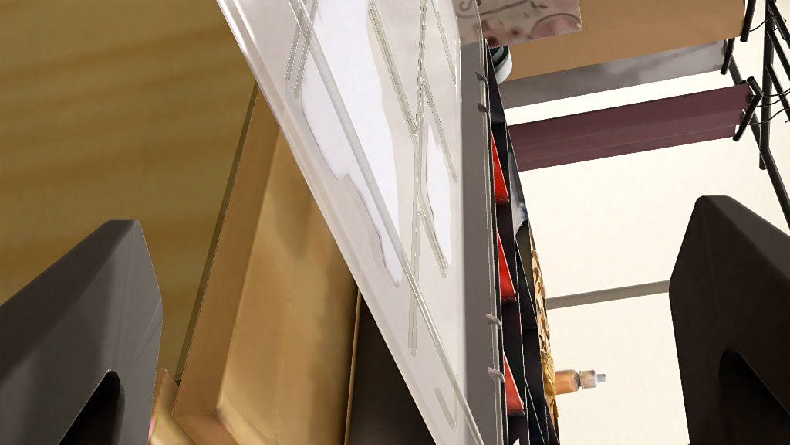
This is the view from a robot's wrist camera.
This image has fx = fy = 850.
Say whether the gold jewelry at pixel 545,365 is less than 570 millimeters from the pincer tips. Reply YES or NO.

YES

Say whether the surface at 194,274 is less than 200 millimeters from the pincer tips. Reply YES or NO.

YES

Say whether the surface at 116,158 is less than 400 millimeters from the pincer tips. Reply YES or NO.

YES

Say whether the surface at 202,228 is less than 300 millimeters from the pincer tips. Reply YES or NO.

YES

